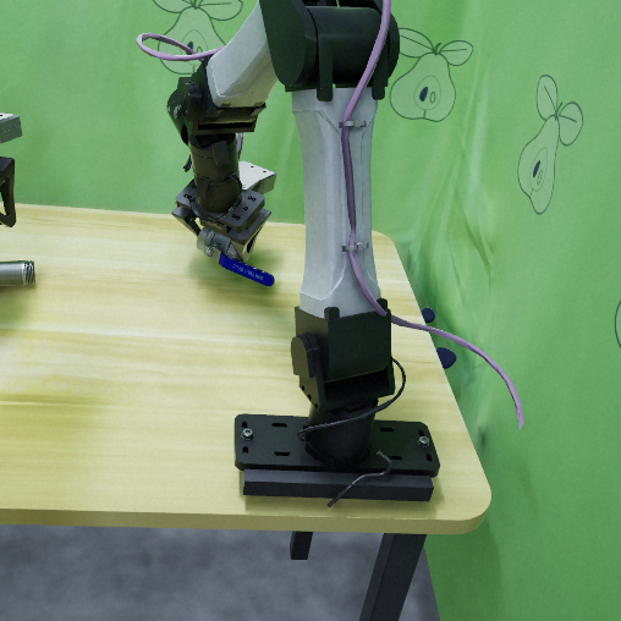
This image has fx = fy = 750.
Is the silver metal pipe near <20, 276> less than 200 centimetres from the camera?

Yes.

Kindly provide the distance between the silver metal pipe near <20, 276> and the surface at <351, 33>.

55.5 centimetres.

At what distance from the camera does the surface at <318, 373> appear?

66.5 centimetres.

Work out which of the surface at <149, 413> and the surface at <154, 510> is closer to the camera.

The surface at <154, 510>.

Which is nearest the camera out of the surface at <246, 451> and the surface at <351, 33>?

The surface at <351, 33>.

